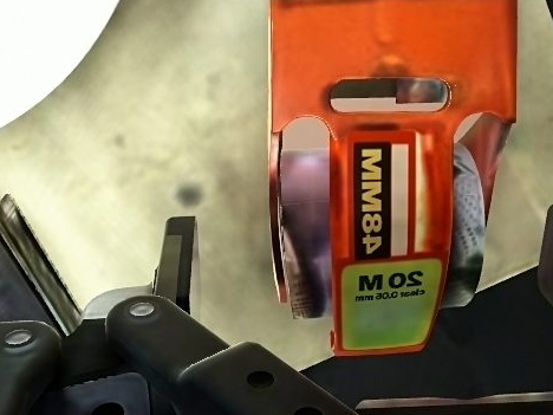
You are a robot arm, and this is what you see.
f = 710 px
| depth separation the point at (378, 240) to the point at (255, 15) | 1.5 in. |
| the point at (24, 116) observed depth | 8.4 in. |
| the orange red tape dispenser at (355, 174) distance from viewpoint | 6.5 in. |
